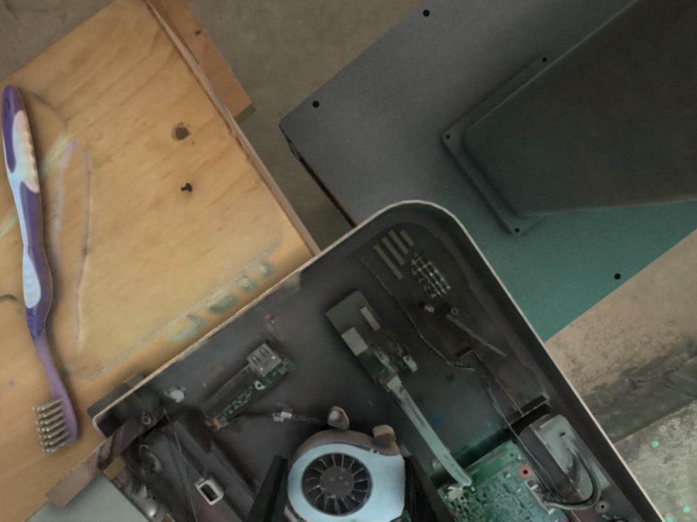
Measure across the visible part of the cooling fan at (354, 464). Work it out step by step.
True size ≈ 5.5 cm
Edges: (291, 464), (404, 464)
Size in the image = 404 − 291 = 113 px
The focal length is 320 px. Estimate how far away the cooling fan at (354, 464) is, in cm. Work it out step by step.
Depth = focal length × true size / size in the image = 320 × 5.5 / 113 = 15.6 cm
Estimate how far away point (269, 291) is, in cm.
15.2
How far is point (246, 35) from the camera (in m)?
0.867
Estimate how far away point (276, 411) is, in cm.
17.6
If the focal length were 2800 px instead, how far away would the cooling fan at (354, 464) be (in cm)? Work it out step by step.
Depth = focal length × true size / size in the image = 2800 × 5.5 / 113 = 136.3 cm
